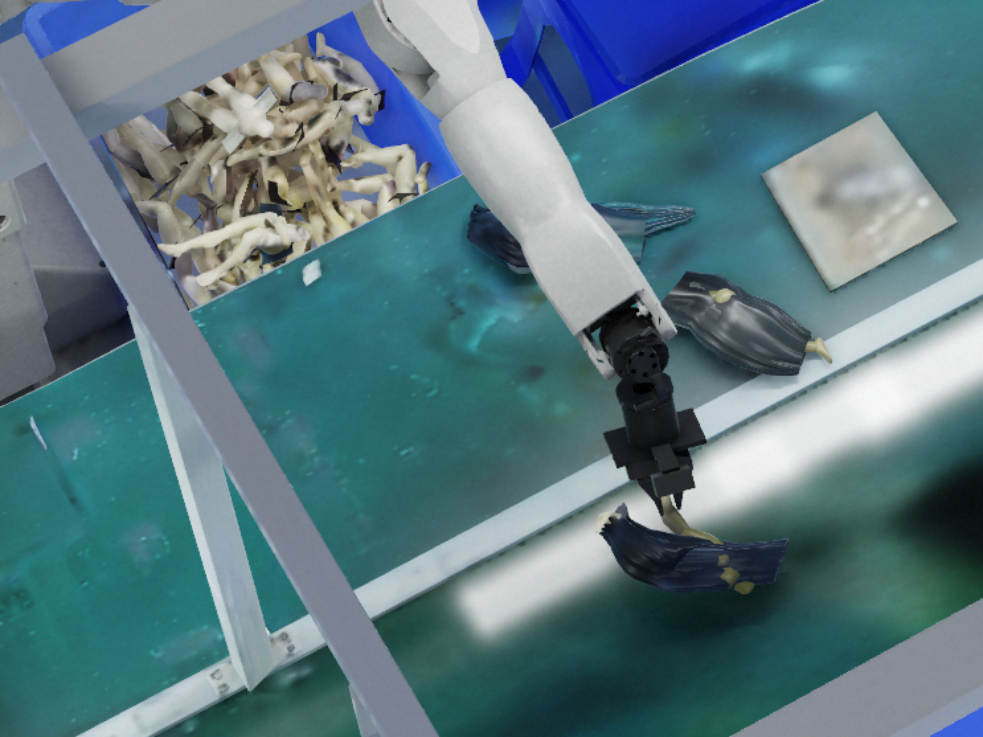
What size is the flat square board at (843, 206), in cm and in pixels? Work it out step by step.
True size ~ 16.8 cm
Edge pixels: (795, 234), (917, 166)
Size in the image = sqrt((917 - 795)**2 + (234 - 166)**2) = 140 px
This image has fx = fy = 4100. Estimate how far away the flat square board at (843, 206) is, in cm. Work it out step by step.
Distance = focal length * true size / size in the image = 4100 * 16.8 / 140 = 492.0 cm
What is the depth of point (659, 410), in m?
4.415
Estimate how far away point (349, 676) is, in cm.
350.0
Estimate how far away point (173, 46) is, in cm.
380.5
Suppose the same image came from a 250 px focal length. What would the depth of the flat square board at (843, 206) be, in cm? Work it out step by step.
Distance = focal length * true size / size in the image = 250 * 16.8 / 140 = 30.0 cm
